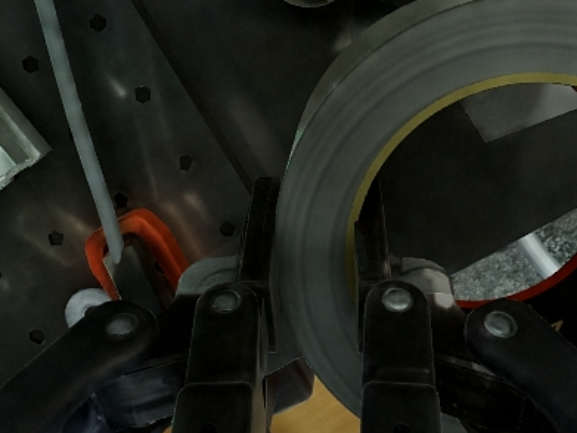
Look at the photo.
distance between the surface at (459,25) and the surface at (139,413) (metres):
0.096
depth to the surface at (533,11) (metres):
0.130
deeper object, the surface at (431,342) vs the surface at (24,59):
surface at (24,59)
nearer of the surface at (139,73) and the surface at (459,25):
surface at (459,25)
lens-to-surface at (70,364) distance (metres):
0.120
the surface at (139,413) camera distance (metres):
0.132
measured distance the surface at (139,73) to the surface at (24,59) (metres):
0.036
